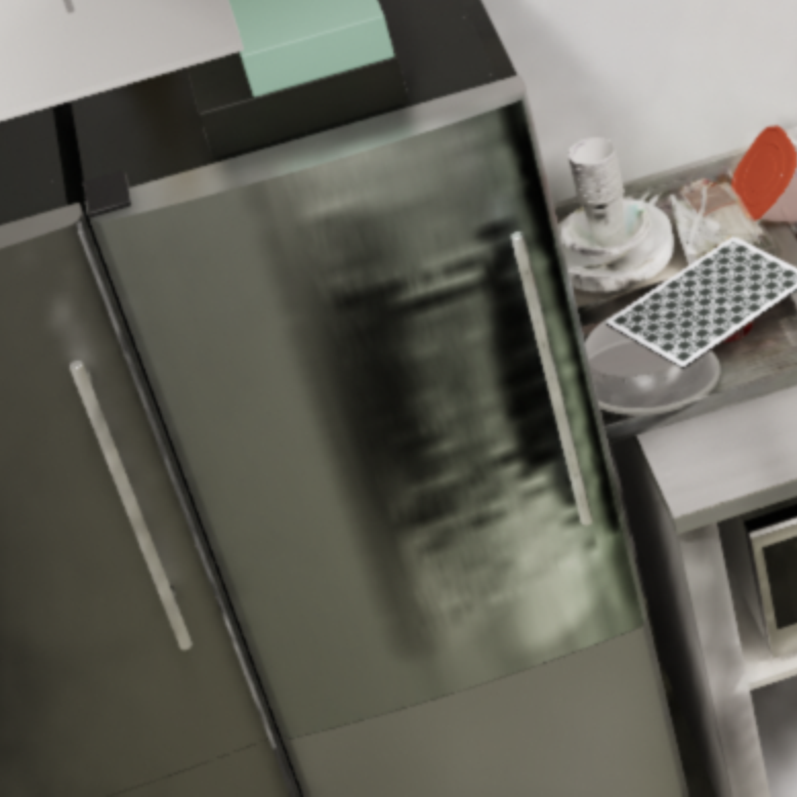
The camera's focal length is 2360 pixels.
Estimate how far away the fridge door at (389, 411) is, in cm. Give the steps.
Real size ≈ 62.9 cm
Edge pixels: (182, 472), (587, 354)
Size in pixels = √((587 - 182)² + (472 - 354)²) = 422 px
Distance from the camera = focal length × real size / size in pixels = 2360 × 62.9 / 422 = 351.8 cm
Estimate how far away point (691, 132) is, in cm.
431.4
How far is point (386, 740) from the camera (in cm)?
389.2
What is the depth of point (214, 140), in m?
3.335
